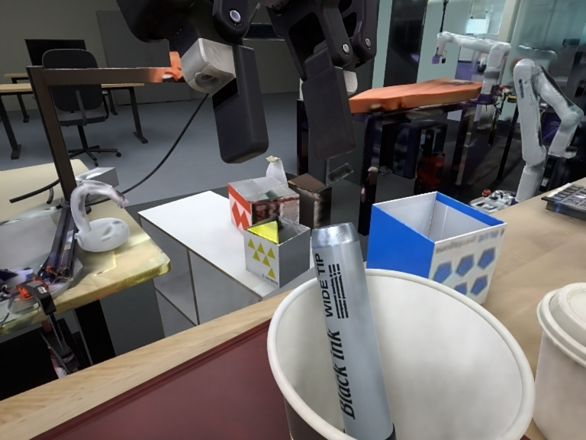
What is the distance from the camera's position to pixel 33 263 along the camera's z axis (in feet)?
1.96

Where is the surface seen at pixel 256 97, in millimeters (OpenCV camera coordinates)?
(-13, -43, 124)

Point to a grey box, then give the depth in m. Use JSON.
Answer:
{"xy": [268, 244], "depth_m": 0.798}

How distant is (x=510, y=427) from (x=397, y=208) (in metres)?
0.30

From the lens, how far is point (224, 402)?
22.2 cm

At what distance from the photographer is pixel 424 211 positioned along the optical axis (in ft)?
1.33

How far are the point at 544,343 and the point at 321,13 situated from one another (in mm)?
239

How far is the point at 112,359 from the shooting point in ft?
0.99

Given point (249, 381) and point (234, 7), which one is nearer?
point (234, 7)

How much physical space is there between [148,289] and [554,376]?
1863 mm

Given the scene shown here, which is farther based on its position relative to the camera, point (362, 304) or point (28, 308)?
point (28, 308)

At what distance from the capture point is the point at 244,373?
0.24 metres

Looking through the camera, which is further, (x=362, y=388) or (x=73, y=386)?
(x=73, y=386)

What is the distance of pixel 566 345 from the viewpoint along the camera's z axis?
20.2cm

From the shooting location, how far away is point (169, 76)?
0.72 m

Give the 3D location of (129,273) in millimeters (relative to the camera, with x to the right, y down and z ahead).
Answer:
(-273, 88, 589)

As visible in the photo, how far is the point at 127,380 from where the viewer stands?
28.4 cm

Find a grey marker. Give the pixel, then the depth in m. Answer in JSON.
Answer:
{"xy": [342, 318], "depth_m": 0.142}

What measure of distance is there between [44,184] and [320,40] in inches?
42.36
